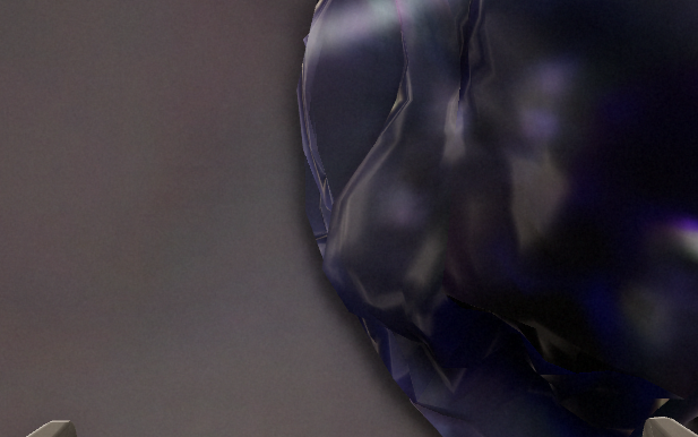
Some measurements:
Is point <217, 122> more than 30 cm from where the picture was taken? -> nope
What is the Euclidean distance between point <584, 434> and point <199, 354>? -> 7.9 cm
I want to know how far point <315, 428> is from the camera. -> 17.6 cm
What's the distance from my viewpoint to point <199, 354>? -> 17.3 cm
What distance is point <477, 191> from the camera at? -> 17.2 cm
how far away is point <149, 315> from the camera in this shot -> 17.2 cm
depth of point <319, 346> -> 17.7 cm
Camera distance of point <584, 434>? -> 17.4 cm
